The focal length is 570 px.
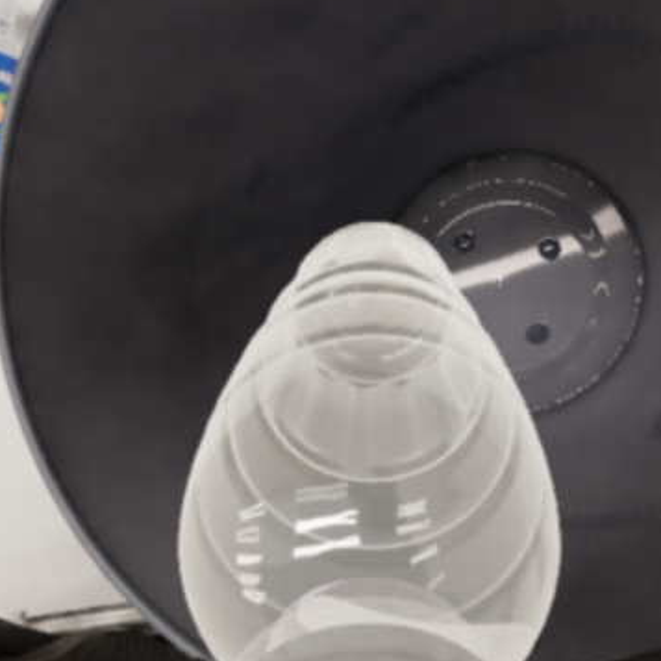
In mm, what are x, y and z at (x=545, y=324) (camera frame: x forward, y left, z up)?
(322, -125, 3)

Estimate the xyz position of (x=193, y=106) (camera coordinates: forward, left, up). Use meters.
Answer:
(0.182, 0.041, 0.068)

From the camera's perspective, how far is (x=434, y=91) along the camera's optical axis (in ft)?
0.80

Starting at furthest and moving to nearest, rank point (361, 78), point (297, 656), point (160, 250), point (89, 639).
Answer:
point (361, 78), point (160, 250), point (297, 656), point (89, 639)

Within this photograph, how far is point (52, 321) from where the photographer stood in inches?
6.33

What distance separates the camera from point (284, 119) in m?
0.22

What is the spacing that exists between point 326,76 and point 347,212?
95mm

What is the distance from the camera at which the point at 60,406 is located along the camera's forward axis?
0.16 m

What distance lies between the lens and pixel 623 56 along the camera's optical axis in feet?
0.57

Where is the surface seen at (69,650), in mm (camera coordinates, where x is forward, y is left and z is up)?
(30, 13, -17)

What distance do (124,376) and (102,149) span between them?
0.07 m

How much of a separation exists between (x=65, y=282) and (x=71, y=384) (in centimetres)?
2.8

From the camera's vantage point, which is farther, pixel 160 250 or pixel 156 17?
pixel 160 250

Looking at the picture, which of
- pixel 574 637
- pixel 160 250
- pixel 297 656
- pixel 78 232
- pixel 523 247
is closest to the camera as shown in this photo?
pixel 297 656

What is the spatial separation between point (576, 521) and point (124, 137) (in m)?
0.18

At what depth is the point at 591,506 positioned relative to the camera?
0.18 metres

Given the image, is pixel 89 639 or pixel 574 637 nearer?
pixel 89 639

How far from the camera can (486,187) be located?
0.34 metres

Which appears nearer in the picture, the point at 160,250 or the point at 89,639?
the point at 89,639

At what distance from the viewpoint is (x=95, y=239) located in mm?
172

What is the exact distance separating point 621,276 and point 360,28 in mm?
204

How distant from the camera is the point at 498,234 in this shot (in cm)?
33.0

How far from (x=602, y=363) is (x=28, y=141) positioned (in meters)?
0.29
